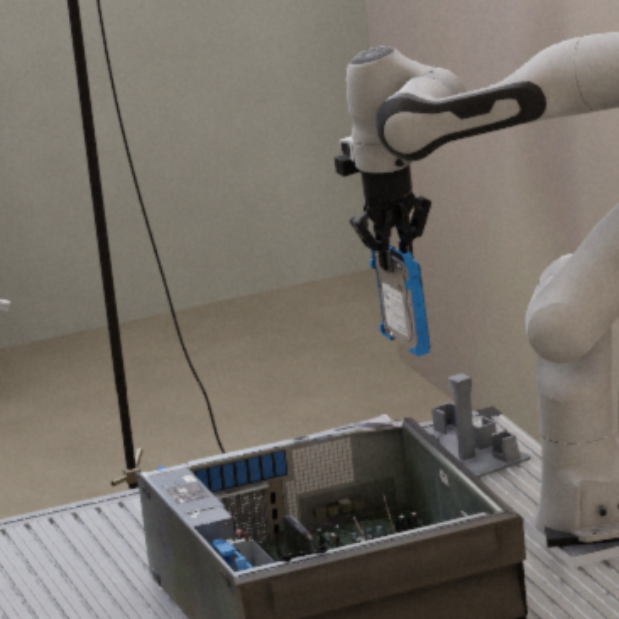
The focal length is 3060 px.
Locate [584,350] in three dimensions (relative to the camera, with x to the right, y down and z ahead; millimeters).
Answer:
(392, 59, 4353)

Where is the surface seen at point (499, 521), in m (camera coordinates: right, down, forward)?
(0.262, 0.292, 4.208)

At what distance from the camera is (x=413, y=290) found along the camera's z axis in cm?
464.0

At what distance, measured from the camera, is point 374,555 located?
4156 mm

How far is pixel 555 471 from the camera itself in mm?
4495

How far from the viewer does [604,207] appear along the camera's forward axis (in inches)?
248.21

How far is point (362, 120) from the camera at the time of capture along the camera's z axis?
454.8 centimetres

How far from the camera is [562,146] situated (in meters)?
6.445

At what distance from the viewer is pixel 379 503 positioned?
15.202 feet

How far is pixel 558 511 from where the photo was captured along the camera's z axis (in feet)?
14.777

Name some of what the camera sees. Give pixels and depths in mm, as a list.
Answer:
- grey parts holder (486, 443): 4906 mm
- blue drive caddy (396, 322): 4713 mm

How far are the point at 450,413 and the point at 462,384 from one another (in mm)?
195
